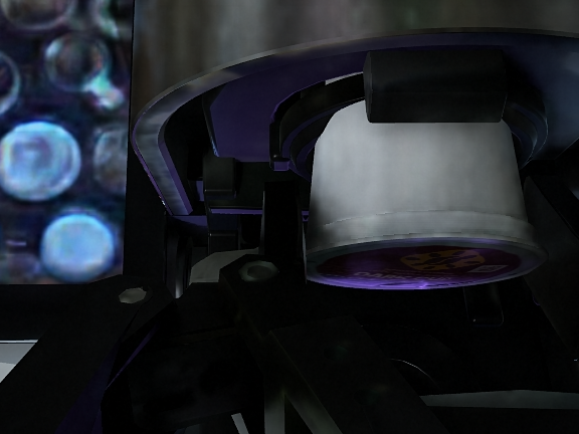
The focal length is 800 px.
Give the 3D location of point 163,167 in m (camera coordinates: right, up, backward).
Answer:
(-0.029, 0.011, -0.185)

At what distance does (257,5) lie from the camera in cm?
12.6

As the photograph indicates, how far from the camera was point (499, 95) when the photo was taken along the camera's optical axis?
139 mm

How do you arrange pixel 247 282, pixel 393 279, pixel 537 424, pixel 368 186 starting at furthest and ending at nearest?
pixel 393 279 > pixel 368 186 > pixel 247 282 > pixel 537 424

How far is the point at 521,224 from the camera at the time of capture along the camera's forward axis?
0.143 m

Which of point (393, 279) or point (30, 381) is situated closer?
point (30, 381)

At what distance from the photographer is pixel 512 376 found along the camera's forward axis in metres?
0.216

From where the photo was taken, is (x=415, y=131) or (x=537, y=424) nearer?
(x=537, y=424)

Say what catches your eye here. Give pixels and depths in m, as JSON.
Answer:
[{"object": "coffee pod", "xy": [374, 191], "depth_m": 0.142}]

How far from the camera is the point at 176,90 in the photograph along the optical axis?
0.456 ft

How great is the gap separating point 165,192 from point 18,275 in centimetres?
5.3

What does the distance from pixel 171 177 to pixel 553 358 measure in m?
0.114

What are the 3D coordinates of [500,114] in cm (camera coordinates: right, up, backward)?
(3.8, 1.8, -14.2)

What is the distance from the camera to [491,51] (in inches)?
5.58

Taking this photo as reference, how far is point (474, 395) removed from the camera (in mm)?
100

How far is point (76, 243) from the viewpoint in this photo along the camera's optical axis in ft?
0.748

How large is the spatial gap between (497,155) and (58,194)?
0.134m

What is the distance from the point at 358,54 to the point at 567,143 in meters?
0.077
